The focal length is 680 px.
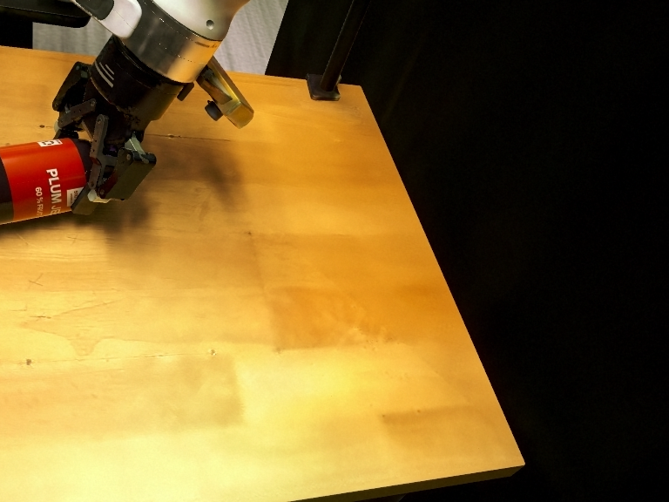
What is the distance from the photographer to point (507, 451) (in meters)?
0.68

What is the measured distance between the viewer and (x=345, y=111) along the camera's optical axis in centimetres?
95.9

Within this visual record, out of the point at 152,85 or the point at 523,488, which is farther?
the point at 523,488

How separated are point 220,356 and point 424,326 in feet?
0.77

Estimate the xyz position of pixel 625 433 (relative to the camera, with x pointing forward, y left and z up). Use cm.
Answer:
(65.2, -27.8, -17.4)

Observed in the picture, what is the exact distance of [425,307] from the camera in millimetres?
765

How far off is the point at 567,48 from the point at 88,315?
0.54 meters

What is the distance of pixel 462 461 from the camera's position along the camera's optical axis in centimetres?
65.0

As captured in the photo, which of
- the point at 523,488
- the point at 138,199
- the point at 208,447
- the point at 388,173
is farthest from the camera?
the point at 388,173

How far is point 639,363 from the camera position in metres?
0.63

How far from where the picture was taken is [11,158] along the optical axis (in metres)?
0.61

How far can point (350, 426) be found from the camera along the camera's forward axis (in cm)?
63.4

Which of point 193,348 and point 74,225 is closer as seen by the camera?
point 193,348

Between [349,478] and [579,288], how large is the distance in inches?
11.52

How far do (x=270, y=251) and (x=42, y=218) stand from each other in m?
0.24

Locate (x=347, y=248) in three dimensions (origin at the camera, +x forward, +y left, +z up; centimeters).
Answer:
(78.4, -1.5, 0.3)

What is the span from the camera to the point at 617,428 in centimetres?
66.0

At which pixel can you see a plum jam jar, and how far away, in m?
[11,195], 0.608 m
